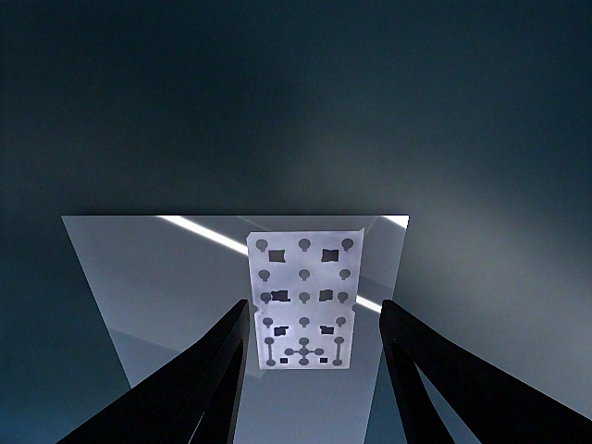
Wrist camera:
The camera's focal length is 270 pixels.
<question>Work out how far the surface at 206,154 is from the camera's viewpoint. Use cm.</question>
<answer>9.3 centimeters.</answer>
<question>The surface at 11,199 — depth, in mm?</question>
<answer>100 millimeters.</answer>
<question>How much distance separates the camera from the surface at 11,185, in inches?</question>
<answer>3.9 inches.</answer>
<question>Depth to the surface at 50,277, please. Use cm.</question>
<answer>11.5 centimeters.</answer>
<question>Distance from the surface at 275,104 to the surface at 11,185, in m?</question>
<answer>0.099 meters.</answer>
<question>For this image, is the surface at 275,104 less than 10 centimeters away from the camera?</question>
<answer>Yep.</answer>
